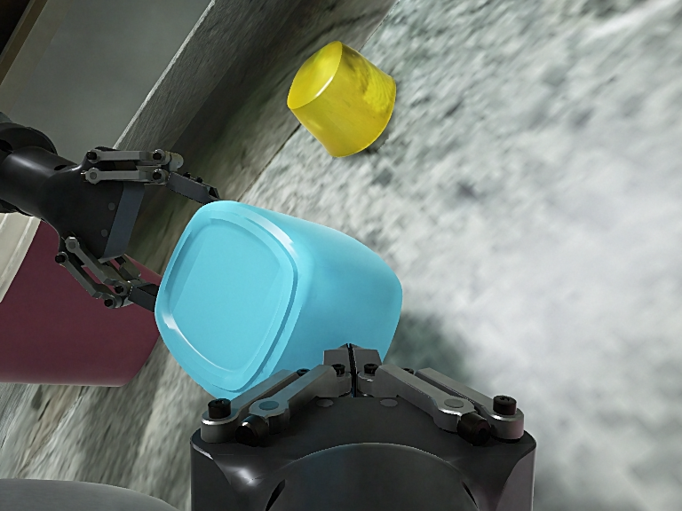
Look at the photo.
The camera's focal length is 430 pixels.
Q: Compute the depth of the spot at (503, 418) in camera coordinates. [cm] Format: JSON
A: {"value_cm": 11.3}
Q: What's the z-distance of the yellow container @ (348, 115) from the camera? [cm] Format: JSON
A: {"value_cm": 42.0}
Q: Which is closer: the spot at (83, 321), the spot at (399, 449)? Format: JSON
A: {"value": "spot at (399, 449)"}
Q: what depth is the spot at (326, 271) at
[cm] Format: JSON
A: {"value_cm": 20.7}
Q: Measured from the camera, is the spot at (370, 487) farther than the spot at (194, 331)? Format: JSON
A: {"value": false}
